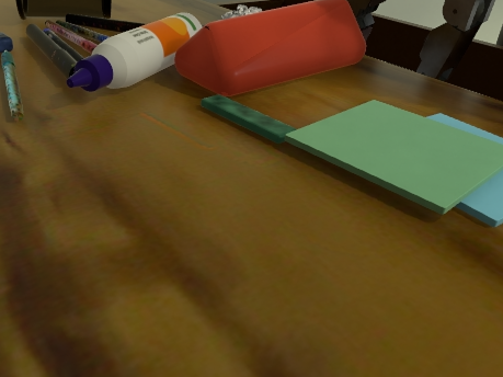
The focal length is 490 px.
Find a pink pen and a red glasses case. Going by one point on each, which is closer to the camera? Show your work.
Pink pen: at (69, 34), depth: about 46.0 cm
Red glasses case: at (297, 29), depth: about 38.6 cm
Comparison: 38.6 < 46.0
Closer: red glasses case
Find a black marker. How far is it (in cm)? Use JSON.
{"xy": [42, 37], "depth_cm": 42.1}
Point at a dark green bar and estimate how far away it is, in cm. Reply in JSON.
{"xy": [276, 127], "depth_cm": 30.0}
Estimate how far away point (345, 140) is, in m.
0.28
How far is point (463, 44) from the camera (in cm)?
51.3
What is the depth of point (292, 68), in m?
0.38
